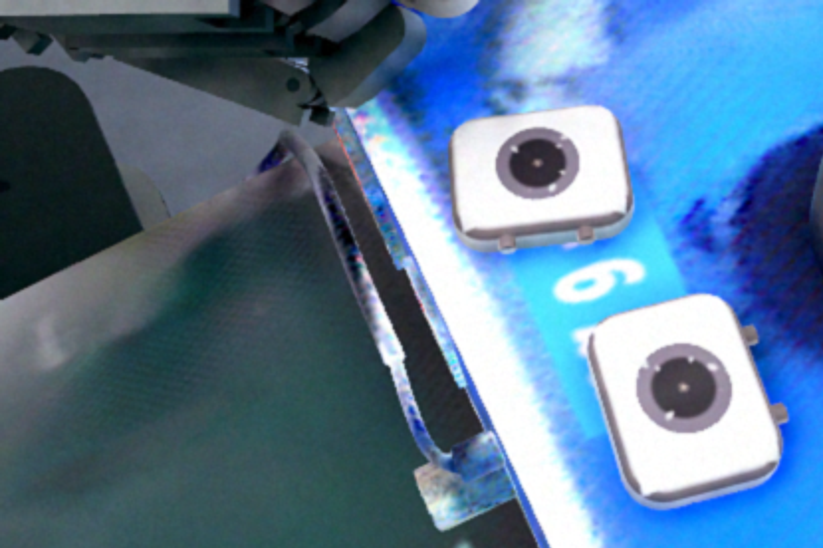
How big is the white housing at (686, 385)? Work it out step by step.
Actual size ≈ 5.1 cm
Edges: (661, 301), (719, 496)
Size in the image = √((719 − 661)² + (496 − 301)²) = 203 px
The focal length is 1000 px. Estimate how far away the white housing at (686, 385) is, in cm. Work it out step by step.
Distance = focal length × actual size ÷ size in the image = 1000 × 5.1 ÷ 203 = 25.1 cm
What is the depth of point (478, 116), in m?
0.30
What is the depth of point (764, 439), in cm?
24.3
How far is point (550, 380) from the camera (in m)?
0.27
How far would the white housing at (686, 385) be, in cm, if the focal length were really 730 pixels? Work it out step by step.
Distance = focal length × actual size ÷ size in the image = 730 × 5.1 ÷ 203 = 18.3 cm
